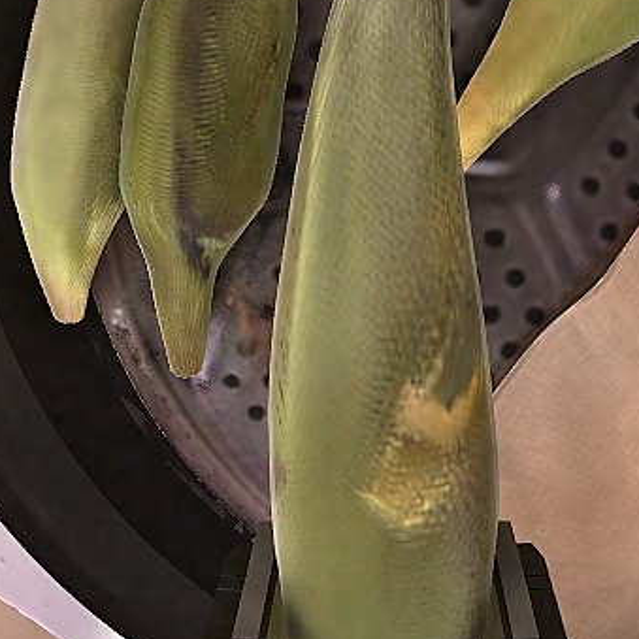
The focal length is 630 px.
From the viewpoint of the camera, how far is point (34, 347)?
0.721 ft

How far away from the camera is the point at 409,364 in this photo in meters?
0.091

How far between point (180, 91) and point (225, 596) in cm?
13.0

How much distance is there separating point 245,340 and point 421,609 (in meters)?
0.158

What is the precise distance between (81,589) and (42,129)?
0.574ft

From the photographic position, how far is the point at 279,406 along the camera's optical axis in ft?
0.345

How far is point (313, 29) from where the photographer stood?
0.197 metres

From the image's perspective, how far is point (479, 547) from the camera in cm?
10.3

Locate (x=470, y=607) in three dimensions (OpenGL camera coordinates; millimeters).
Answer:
(28, -53, -105)

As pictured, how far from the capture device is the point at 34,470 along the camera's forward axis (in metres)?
0.221

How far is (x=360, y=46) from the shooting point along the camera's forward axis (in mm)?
87

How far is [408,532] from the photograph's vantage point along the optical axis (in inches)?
3.79

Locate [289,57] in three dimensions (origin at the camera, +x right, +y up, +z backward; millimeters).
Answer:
(-10, 78, -177)

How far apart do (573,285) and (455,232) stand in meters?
0.145

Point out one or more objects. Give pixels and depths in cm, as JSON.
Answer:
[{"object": "small green corn cob", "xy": [187, 21], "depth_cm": 15.7}]
